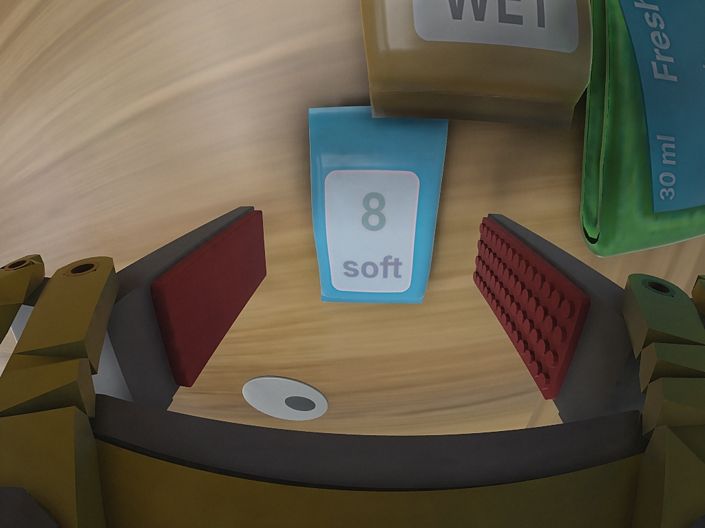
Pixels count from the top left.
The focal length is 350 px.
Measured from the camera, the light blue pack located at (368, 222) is 128 millimetres away.
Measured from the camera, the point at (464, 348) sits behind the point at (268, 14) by 103 millimetres.
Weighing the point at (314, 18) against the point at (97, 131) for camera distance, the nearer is the point at (314, 18).
